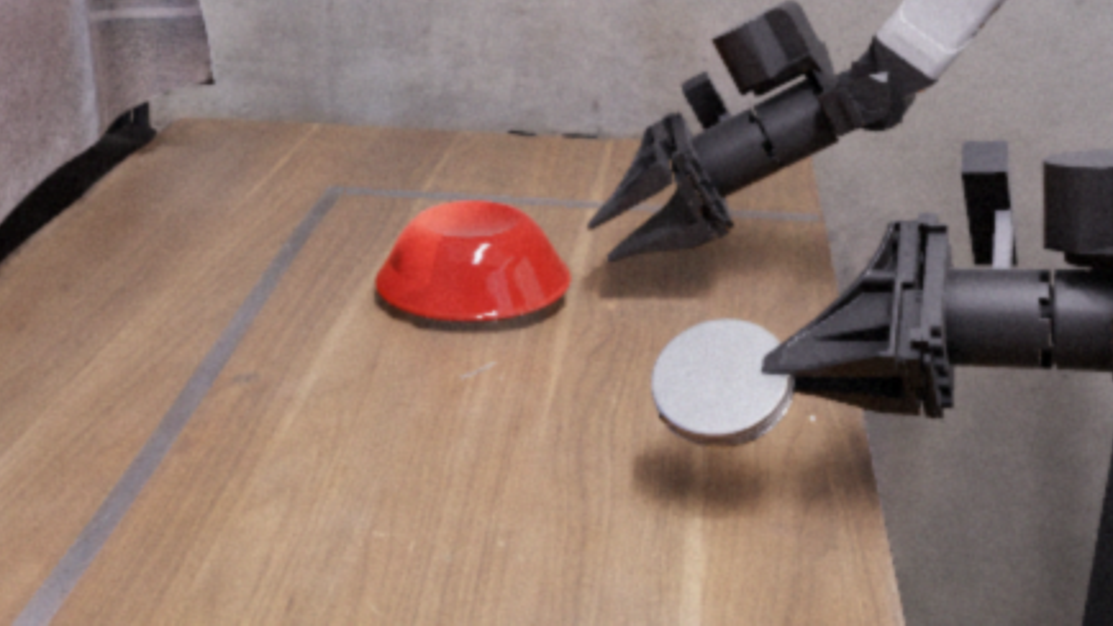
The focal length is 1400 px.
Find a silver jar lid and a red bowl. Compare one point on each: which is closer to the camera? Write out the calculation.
Silver jar lid: at (698, 409), depth: about 83.4 cm
Red bowl: at (452, 255), depth: about 111.2 cm
Depths: 83.4 < 111.2
Closer: silver jar lid
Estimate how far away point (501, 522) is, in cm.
85.6
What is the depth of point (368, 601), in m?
0.783
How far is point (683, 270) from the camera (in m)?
1.224
